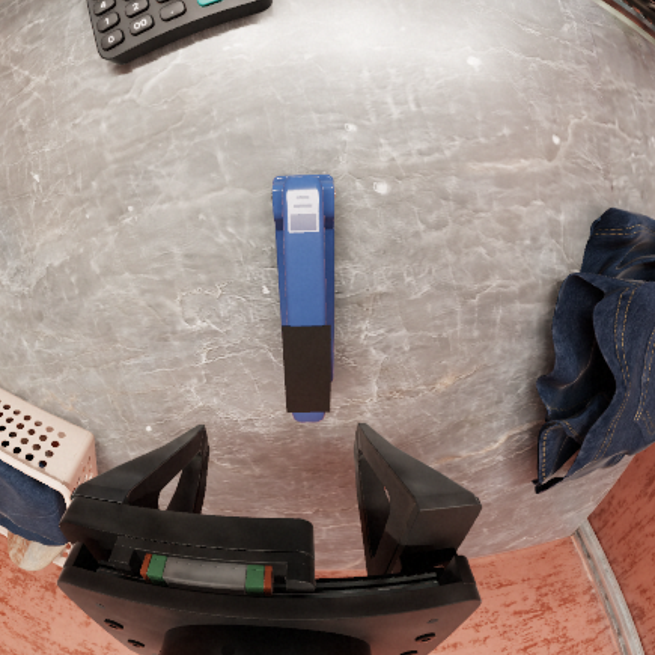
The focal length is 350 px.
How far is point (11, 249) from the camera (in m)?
0.218
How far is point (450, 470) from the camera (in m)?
0.323
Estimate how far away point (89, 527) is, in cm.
6.9
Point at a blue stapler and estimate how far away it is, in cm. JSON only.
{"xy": [310, 395], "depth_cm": 20.8}
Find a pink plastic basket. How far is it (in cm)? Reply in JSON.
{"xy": [74, 447], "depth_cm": 28.5}
